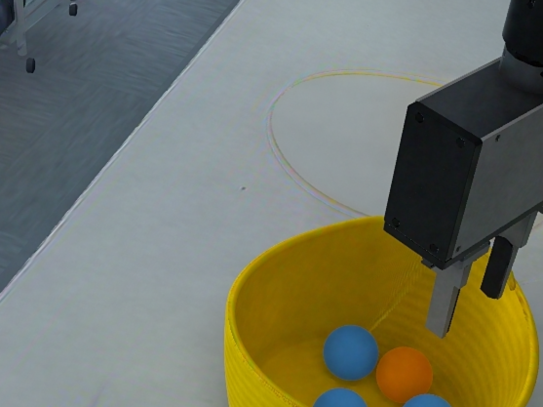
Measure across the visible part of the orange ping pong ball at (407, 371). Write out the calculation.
Physical size ≈ 3.9 cm
Endpoints: (378, 385), (429, 362)
Apparent size = √((429 - 378)² + (385 - 362)²) = 56 px
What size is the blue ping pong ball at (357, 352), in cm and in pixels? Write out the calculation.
Physical size ≈ 3.9 cm
Endpoints: (322, 352), (378, 352)
Apparent size = 378 - 322 = 56 px
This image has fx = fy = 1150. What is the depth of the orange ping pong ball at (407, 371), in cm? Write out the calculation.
Depth = focal length · physical size / apparent size = 1150 · 3.9 / 56 = 80.1 cm
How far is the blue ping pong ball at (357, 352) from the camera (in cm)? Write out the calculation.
Depth = focal length · physical size / apparent size = 1150 · 3.9 / 56 = 80.1 cm
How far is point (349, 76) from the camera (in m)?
1.14
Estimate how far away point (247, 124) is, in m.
1.07
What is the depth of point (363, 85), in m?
1.13
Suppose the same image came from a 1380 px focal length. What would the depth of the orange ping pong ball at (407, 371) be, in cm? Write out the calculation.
Depth = focal length · physical size / apparent size = 1380 · 3.9 / 56 = 96.1 cm
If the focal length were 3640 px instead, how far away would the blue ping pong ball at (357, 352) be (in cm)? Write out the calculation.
Depth = focal length · physical size / apparent size = 3640 · 3.9 / 56 = 253.5 cm
